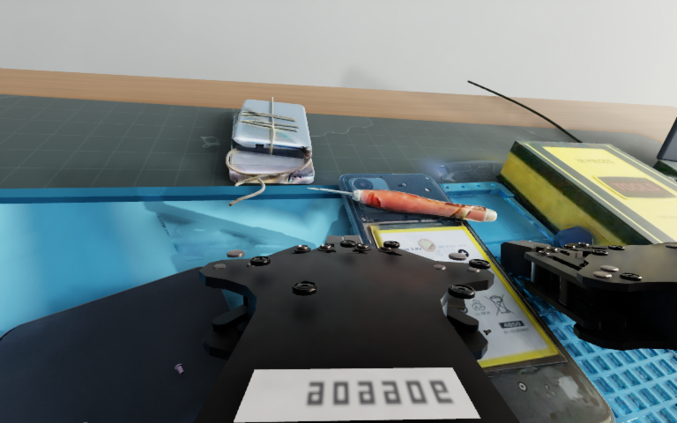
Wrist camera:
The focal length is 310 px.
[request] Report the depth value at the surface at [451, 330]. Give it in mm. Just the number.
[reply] 63
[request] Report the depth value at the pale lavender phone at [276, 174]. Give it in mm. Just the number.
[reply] 220
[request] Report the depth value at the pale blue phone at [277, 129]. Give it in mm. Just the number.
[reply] 258
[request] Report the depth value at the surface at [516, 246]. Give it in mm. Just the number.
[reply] 179
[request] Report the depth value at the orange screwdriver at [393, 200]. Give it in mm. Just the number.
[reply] 192
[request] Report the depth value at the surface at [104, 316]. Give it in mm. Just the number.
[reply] 128
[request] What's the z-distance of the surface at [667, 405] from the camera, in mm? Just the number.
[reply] 137
